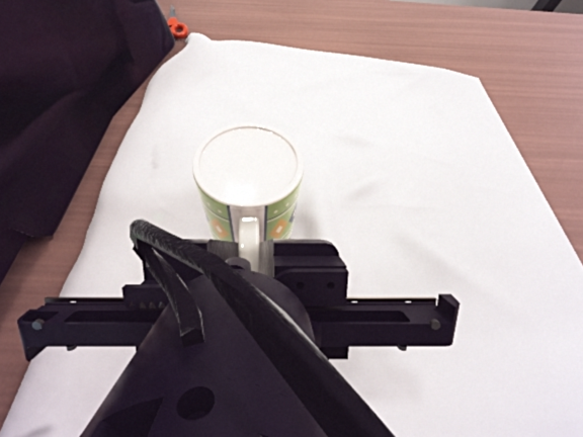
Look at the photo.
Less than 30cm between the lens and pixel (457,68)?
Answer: No.
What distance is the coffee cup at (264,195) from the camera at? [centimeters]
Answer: 17.1cm.
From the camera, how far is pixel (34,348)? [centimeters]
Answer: 9.7cm.
